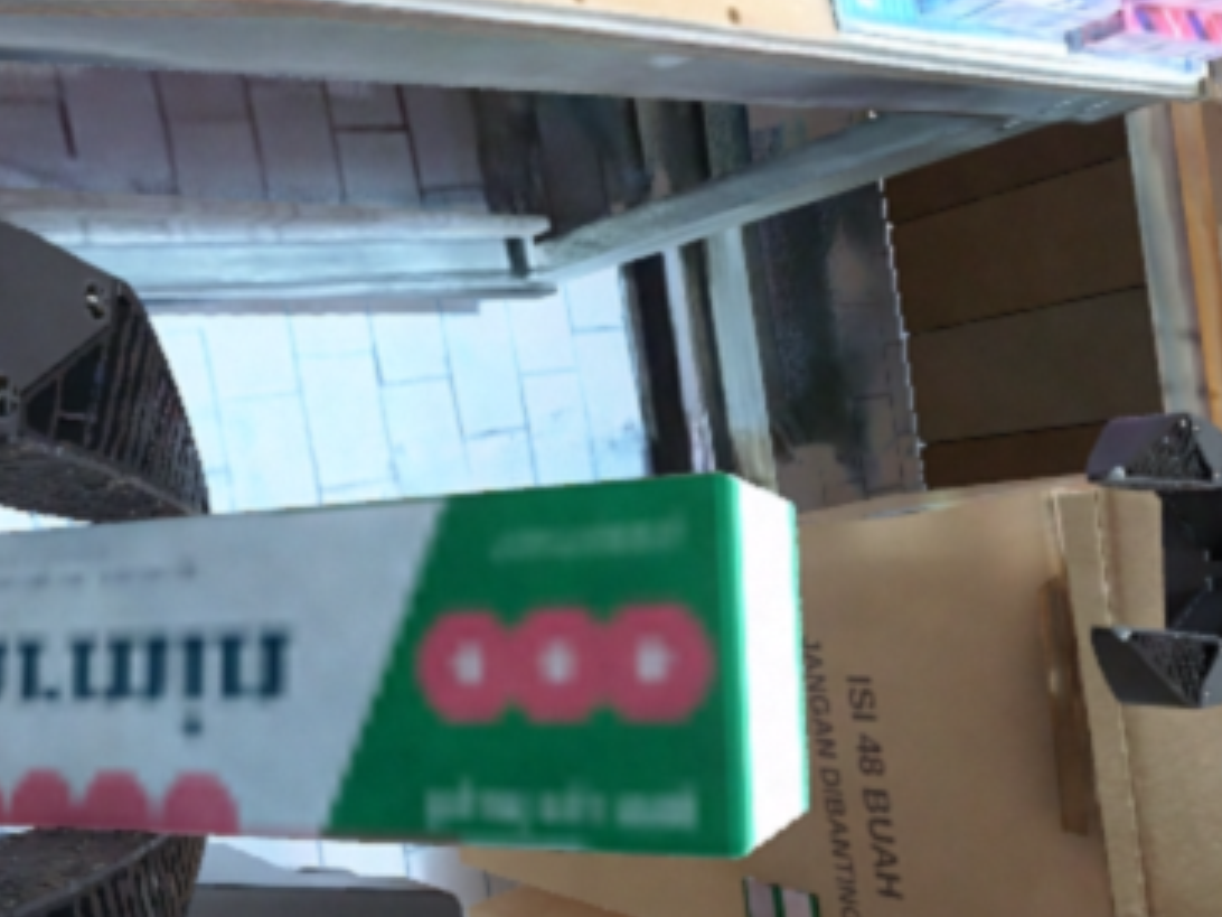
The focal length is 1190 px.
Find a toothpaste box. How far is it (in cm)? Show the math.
Location: (233, 713)
Edges: (258, 511), (258, 839)
Size in pixels = 839 − 511 = 328 px
Physical size ≈ 4.3 cm
Distance from the camera = focal length × physical size ÷ size in pixels = 1190 × 4.3 ÷ 328 = 15.6 cm
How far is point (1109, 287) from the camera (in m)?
1.71
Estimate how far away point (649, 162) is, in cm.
165.4
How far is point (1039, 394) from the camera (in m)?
1.81
